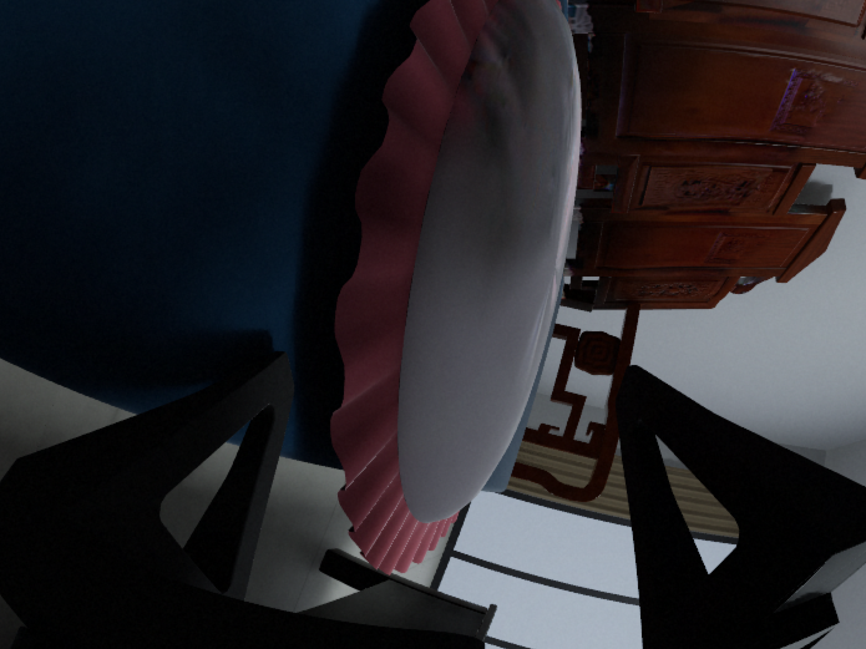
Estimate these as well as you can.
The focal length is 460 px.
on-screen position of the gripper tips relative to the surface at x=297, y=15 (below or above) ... Below.
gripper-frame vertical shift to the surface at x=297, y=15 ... Up: 0.089 m.
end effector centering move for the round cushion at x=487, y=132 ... Right: 0.008 m, then up: 0.050 m.
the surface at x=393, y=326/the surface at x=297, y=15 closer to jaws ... The surface at x=393, y=326.
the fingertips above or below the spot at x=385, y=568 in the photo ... Above.
